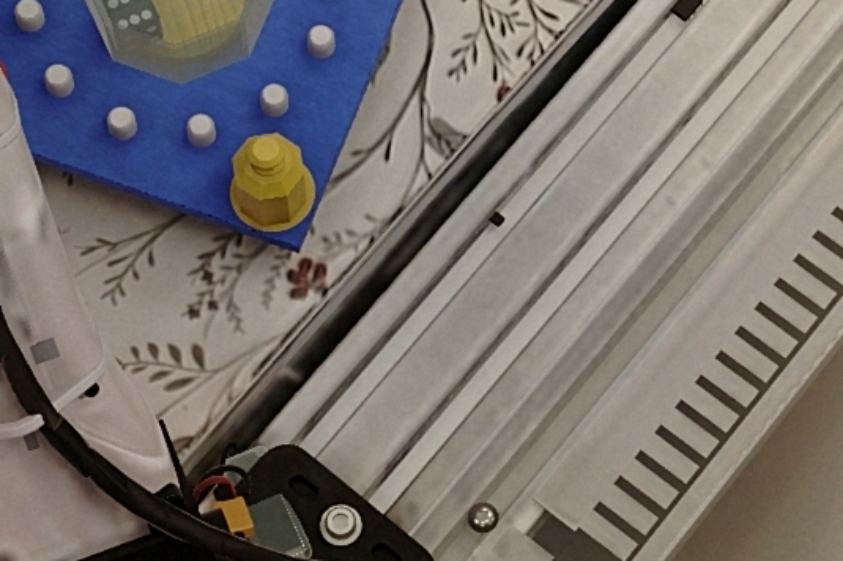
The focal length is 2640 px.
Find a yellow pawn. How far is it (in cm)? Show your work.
Position in the image: (263, 172)
Edge pixels: (236, 185), (303, 174)
Span in pixels = √((303 - 236)² + (185 - 174)²) = 68 px
True span ≈ 2.2 cm
Distance from the camera = focal length · true span / span in pixels = 2640 · 2.2 / 68 = 85.4 cm
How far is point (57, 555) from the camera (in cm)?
68.5
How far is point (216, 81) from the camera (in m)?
0.886
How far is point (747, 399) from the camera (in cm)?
88.3
